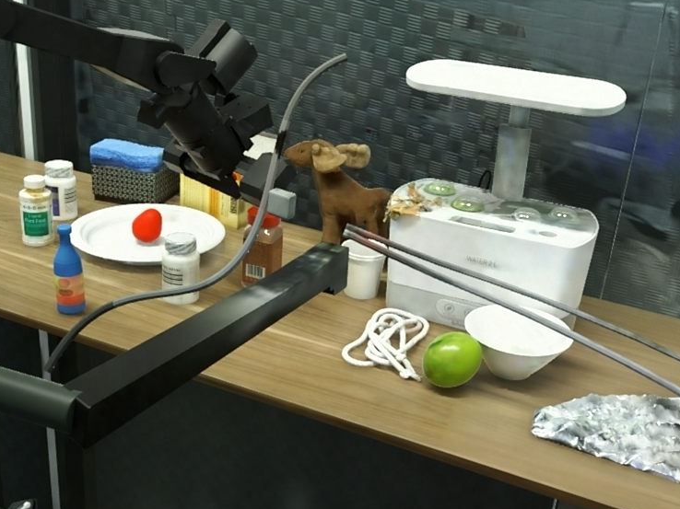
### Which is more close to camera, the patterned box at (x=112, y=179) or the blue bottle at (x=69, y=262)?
The blue bottle

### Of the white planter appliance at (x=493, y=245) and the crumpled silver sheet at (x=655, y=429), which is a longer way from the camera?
The white planter appliance

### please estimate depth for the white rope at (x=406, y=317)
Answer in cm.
Roughly 105.4 centimeters

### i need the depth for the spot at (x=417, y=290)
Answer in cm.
Roughly 105.3 centimeters

